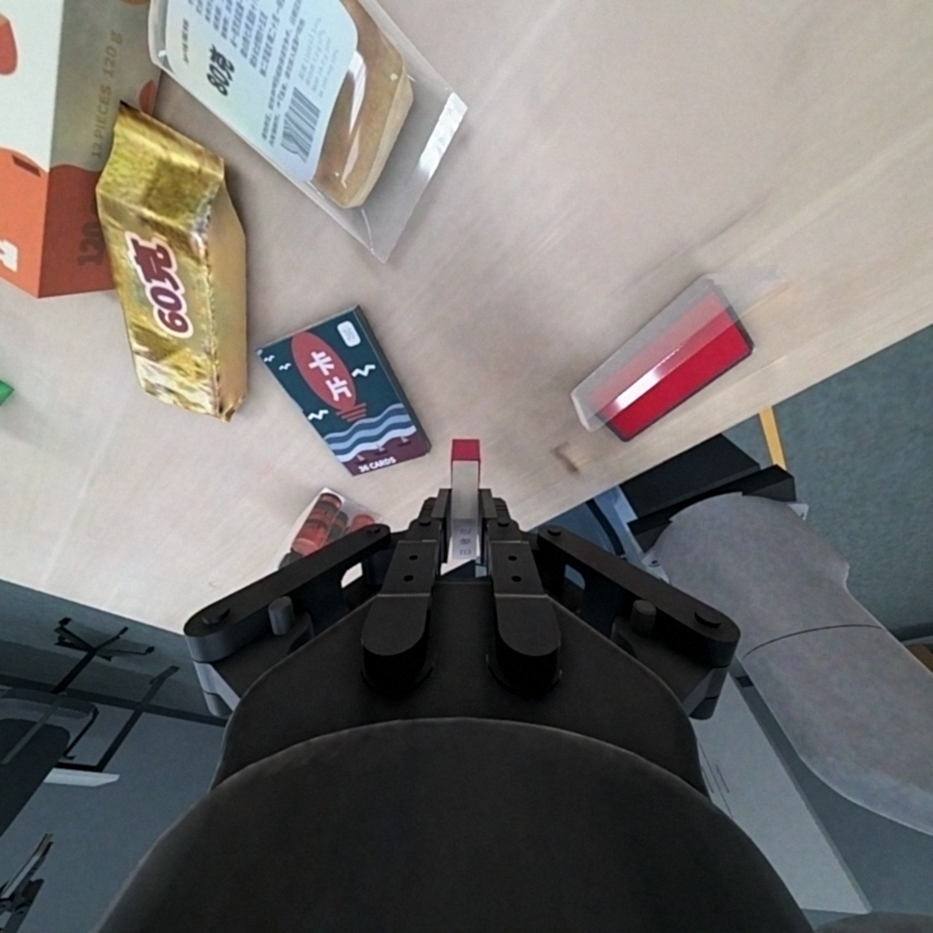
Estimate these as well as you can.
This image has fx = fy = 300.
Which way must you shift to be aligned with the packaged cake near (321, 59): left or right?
Easy: left.
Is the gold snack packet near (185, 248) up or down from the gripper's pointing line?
It's up.
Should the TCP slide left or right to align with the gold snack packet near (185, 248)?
Confirmed: left.
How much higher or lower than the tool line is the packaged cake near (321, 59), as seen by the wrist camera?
Jog 20.4 cm up.
